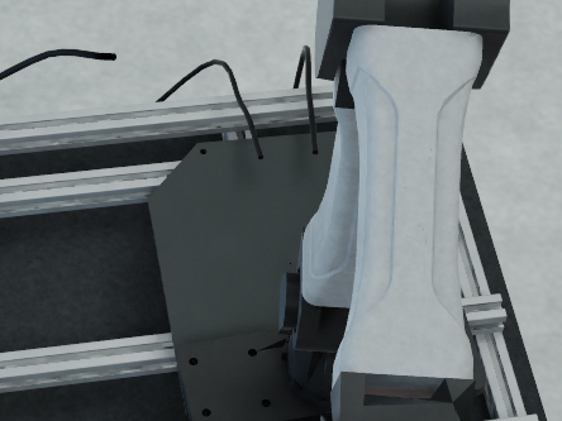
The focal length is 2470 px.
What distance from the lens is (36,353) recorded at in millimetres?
1666

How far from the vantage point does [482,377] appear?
5.396 ft

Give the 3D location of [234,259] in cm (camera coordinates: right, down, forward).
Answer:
(-3.2, 3.4, 170.0)

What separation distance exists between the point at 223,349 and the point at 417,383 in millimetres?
440

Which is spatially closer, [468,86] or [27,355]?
[468,86]

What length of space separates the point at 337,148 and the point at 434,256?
22.3cm

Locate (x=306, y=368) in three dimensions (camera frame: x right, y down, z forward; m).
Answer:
(0.017, 0.102, 1.599)

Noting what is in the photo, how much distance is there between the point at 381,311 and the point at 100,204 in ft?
1.938

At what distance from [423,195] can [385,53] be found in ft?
0.247

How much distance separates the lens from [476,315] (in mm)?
1716

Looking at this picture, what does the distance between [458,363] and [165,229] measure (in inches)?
21.28

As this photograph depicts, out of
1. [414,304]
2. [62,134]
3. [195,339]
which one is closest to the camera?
[414,304]

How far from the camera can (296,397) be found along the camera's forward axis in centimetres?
162.3

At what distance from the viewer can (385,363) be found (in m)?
1.196

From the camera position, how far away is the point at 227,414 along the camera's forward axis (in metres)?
1.611

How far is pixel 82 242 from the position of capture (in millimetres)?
1773

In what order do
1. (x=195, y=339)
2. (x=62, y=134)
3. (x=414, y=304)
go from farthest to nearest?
(x=62, y=134) → (x=195, y=339) → (x=414, y=304)

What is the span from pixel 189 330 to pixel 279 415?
9.5 cm

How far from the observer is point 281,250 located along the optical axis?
1.708 metres

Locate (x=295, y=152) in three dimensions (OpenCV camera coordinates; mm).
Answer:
(10, -41, 1758)

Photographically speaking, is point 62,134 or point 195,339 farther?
point 62,134

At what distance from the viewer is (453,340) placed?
1201 millimetres

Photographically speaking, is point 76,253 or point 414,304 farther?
point 76,253
